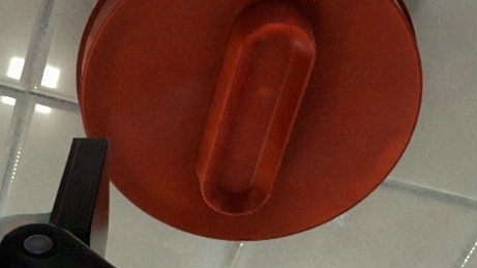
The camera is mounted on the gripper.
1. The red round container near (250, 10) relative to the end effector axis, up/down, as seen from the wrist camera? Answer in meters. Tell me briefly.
Approximately 0.010 m up.
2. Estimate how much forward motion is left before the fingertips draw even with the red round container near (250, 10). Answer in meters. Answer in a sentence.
The red round container near (250, 10) is 0.085 m ahead.
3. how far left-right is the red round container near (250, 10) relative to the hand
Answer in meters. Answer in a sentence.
That's 0.003 m to the left.
